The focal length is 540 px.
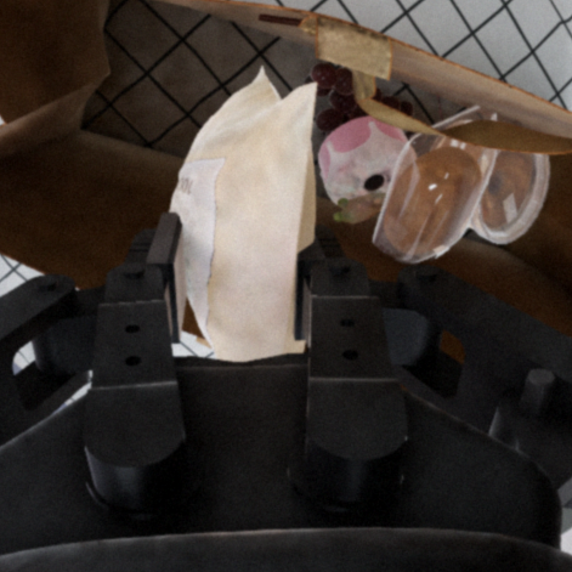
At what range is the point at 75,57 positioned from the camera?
256 mm

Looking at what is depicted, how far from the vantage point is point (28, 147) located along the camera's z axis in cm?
29.8

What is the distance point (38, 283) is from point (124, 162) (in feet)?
0.88

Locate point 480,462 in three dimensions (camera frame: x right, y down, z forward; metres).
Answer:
(0.026, 0.024, 0.069)

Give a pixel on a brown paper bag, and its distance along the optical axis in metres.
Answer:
(30,183), 0.247 metres

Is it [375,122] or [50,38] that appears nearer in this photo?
[50,38]

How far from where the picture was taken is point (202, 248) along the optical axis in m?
0.13

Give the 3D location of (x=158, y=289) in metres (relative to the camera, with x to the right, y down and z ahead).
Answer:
(-0.026, 0.001, 0.108)

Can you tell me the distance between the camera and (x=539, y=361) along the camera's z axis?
0.283 ft

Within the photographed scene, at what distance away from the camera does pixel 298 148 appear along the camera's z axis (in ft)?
0.36

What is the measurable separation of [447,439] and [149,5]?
388 mm

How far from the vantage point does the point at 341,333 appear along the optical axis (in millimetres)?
87

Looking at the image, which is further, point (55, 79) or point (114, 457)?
point (55, 79)

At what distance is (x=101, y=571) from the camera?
2.8 centimetres

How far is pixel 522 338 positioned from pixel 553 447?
2.2 centimetres

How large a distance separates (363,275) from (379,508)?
61mm

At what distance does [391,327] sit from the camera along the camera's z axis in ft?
0.38

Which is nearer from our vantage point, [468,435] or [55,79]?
[468,435]
